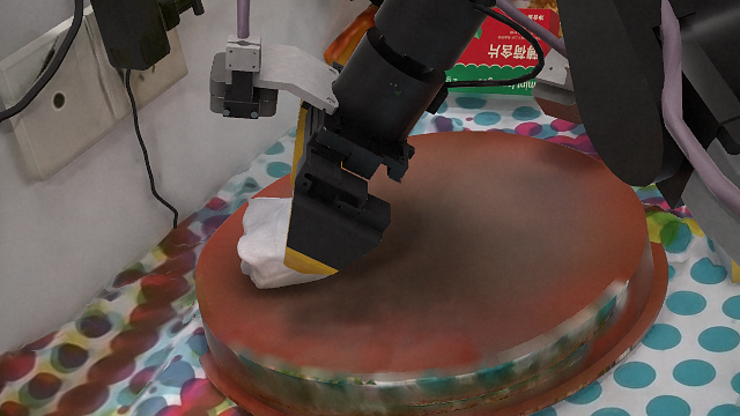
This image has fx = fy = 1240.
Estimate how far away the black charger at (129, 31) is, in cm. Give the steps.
True span ≈ 4.3 cm
Edge pixels: (103, 39), (162, 22)
Span in the image = √((162 − 103)² + (39 − 22)²) = 61 px
Distance = focal length × true span ÷ span in the image = 1240 × 4.3 ÷ 61 = 87.4 cm
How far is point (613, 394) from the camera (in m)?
0.736
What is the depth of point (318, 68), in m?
0.776
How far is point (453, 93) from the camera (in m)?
1.081
